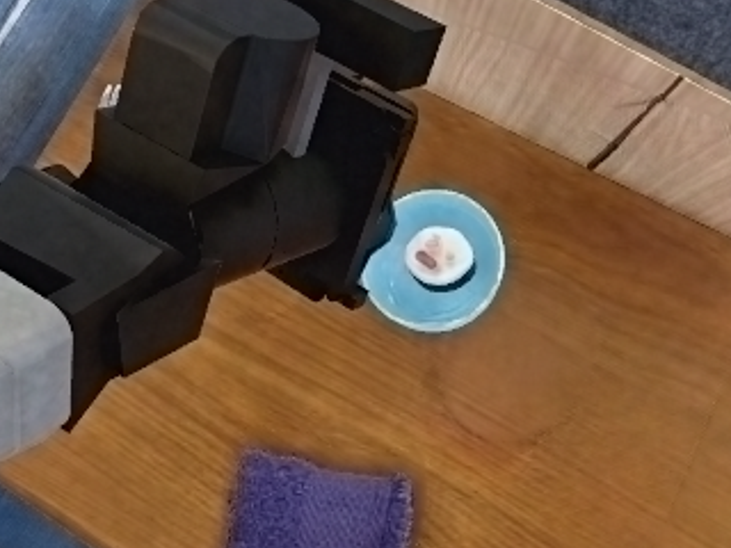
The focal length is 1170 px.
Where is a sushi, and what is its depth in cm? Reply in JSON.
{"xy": [442, 263], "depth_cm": 60.4}
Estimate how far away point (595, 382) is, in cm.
66.5
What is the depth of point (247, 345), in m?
0.721
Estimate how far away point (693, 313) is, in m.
0.659
